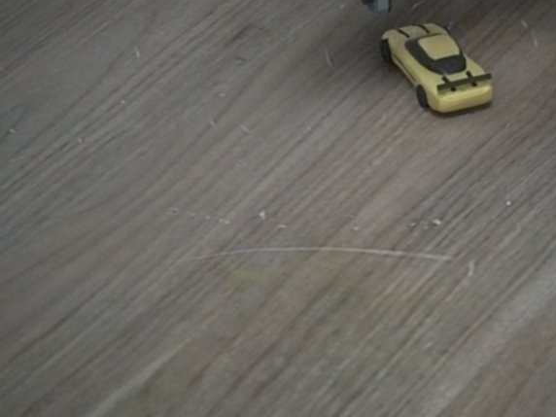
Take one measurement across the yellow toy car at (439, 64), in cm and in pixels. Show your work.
Physical span ≈ 2.9 cm
Endpoints: (416, 87), (459, 45)
Span in the image = √((459 − 416)² + (87 − 45)²) = 60 px
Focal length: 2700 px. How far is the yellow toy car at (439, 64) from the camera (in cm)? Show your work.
Depth = focal length × physical span / span in the image = 2700 × 2.9 / 60 = 130.5 cm
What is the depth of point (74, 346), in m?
1.072
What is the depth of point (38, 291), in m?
1.102
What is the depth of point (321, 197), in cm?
115.8
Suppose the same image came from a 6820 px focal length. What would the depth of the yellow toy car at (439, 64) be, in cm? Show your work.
Depth = focal length × physical span / span in the image = 6820 × 2.9 / 60 = 329.6 cm
